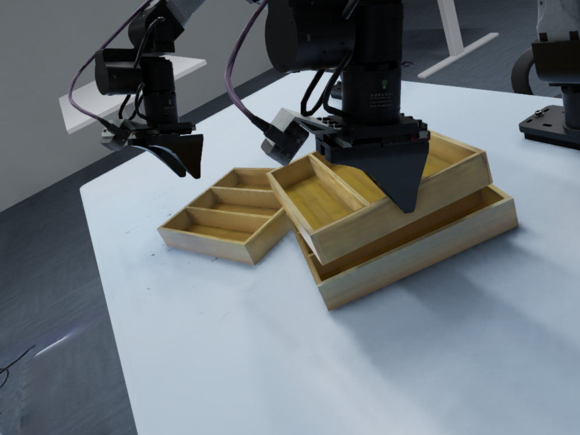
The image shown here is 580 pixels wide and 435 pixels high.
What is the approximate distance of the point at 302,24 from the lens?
16.20 inches

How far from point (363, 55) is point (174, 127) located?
50.0 cm

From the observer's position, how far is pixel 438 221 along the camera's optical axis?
668mm

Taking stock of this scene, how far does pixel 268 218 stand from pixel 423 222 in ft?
0.807

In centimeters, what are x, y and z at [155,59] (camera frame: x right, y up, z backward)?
(-22.7, 26.7, -87.0)

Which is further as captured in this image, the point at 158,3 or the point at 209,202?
the point at 209,202

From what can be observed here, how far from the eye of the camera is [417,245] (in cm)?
59.5

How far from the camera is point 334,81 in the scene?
1.437 feet

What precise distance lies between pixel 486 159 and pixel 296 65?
0.250m

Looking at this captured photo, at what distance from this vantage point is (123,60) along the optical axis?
0.835 metres

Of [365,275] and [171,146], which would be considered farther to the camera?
[171,146]

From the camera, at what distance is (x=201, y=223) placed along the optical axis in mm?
955

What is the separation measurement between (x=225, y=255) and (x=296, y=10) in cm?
47.1

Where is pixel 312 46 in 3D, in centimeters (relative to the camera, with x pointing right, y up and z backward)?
(1.9, 14.0, -42.1)

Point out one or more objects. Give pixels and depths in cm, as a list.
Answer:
- wooden utensil box (213, 228): 91.6 cm

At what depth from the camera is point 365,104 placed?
1.562ft

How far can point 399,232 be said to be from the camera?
664 millimetres

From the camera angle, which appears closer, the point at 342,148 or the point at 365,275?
the point at 342,148
